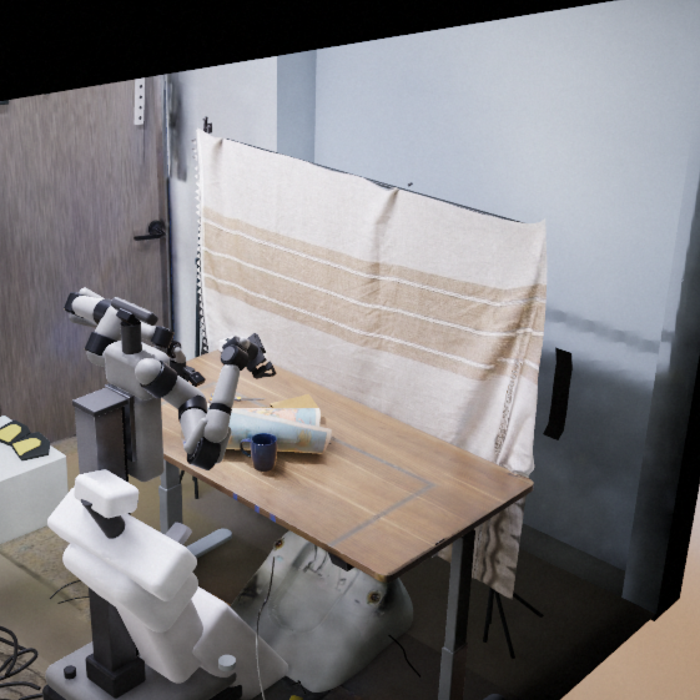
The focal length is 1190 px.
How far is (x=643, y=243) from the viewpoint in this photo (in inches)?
173.55

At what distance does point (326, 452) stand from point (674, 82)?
1.761 meters

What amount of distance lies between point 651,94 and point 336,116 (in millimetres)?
1556

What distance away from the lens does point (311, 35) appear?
2.281 metres

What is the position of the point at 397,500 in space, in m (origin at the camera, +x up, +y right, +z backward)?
(-0.471, 0.148, -3.721)

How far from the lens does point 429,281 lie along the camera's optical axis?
3.923 meters

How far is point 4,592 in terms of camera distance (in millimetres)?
4669

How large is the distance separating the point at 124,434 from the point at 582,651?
196.1 cm

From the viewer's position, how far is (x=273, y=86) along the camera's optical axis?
5.135 m

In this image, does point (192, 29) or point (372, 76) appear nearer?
point (192, 29)

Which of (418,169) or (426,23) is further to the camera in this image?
(418,169)

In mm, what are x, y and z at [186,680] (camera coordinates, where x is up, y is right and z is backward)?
(-1091, -539, -3950)

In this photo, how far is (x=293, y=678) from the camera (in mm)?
4251

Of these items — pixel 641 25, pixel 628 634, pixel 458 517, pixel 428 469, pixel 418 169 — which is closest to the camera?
pixel 458 517

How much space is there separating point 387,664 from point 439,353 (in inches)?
47.06

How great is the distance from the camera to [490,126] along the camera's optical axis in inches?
185.87

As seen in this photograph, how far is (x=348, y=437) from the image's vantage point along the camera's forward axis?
13.403 feet
